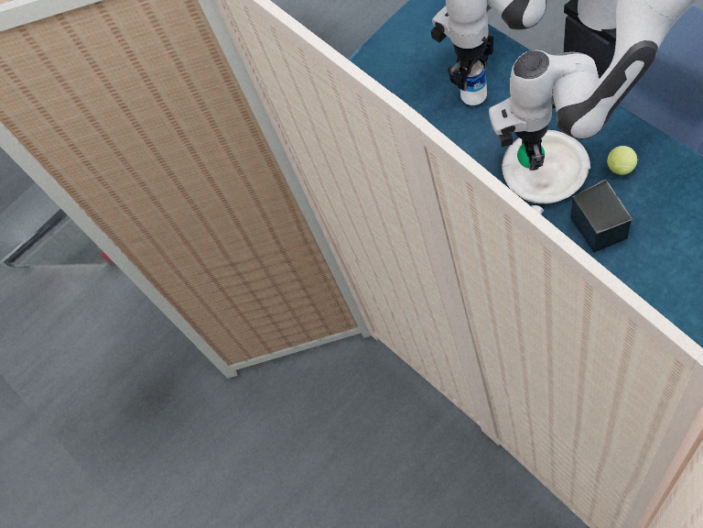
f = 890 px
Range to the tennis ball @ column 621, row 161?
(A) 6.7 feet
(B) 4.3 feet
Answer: (A)
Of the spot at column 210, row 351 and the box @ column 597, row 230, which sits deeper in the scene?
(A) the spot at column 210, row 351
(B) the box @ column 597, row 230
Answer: (A)
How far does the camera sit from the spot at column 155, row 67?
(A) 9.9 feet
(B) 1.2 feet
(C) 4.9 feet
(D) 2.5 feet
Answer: (C)
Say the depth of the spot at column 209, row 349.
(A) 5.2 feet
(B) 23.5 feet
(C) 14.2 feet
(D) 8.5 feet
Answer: (D)
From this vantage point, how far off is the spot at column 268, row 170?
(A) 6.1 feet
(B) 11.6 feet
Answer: (A)
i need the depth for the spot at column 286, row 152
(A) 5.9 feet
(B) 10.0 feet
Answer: (A)
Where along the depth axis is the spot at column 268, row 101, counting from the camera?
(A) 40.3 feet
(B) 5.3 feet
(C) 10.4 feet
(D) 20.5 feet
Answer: (B)
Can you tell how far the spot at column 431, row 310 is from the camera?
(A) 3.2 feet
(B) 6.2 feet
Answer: (B)
